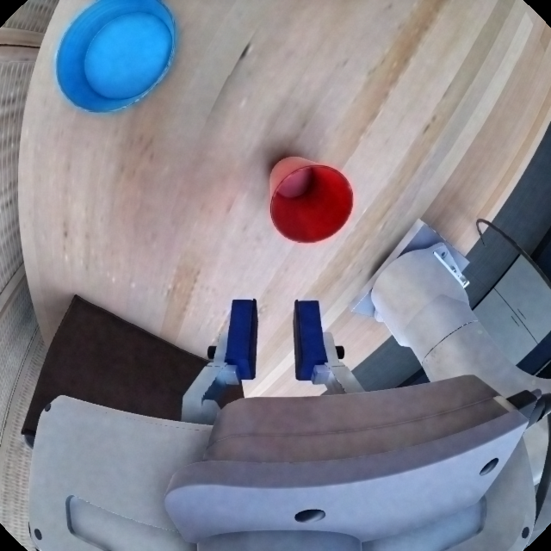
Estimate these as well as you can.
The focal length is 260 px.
I want the one farther from the camera, the surface at (135, 473) or the blue bowl near (138, 40).
Answer: the blue bowl near (138, 40)
I want the one farther from the camera, the surface at (82, 425) or the red cup near (311, 194).
Answer: the red cup near (311, 194)
I want the one farther from the camera, the surface at (198, 427) or the surface at (249, 468).
Answer: the surface at (198, 427)
I want the one farther from the camera, the surface at (26, 365) or the surface at (113, 54).
Answer: the surface at (26, 365)
Please give distance of the blue bowl near (138, 40) from the red cup near (311, 194). Answer in inches.
Answer: 10.2 in
